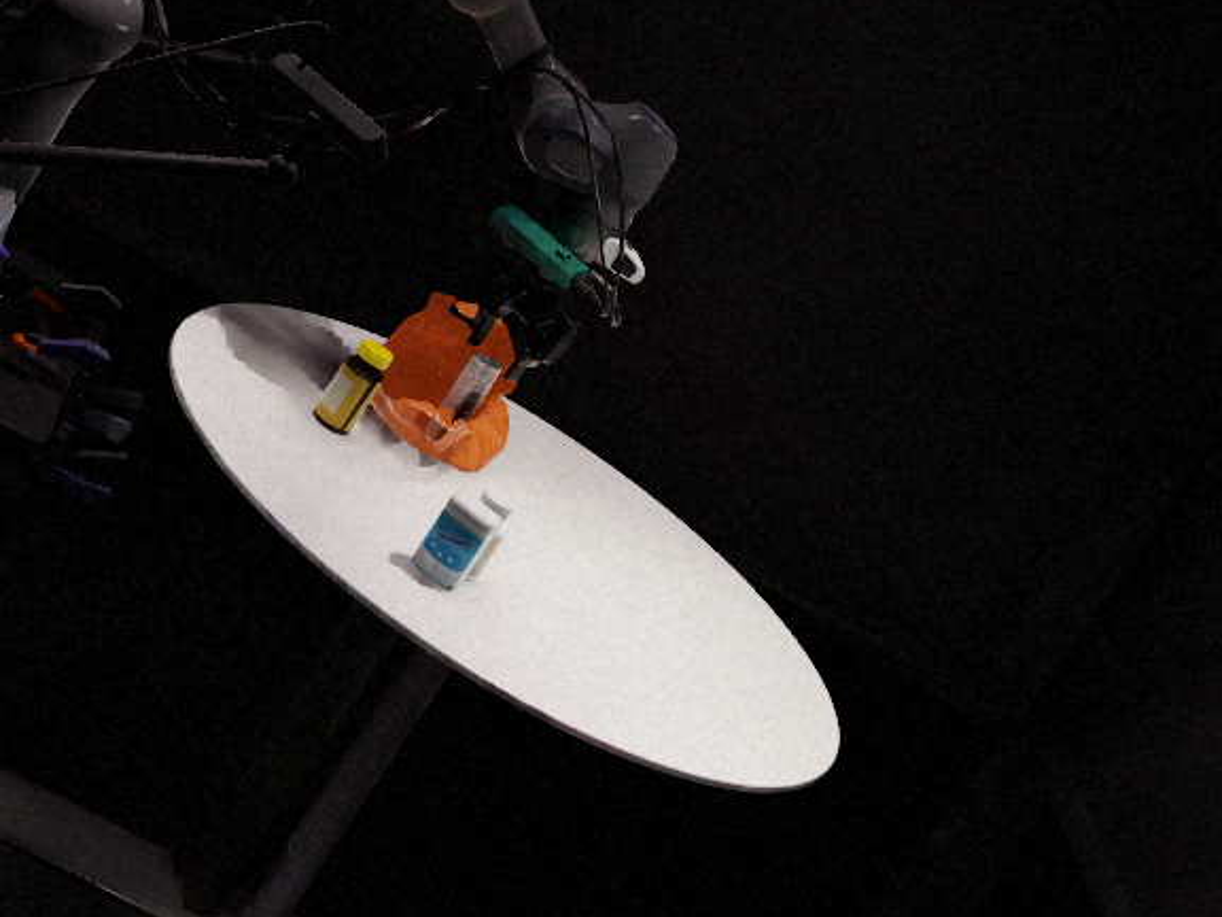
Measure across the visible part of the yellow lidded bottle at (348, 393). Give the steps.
Real span ~ 9.0 cm
Opposite edges: (326, 428), (369, 363)
Apparent span = sqrt((369 - 326)**2 + (428 - 363)**2) = 78 px
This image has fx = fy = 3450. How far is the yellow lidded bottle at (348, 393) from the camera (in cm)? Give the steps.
Depth = focal length * real span / apparent span = 3450 * 9.0 / 78 = 398.1 cm
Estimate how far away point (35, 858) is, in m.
4.98
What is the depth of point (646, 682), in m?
3.81
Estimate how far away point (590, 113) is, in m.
3.94
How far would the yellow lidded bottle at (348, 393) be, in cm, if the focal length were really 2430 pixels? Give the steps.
Depth = focal length * real span / apparent span = 2430 * 9.0 / 78 = 280.4 cm
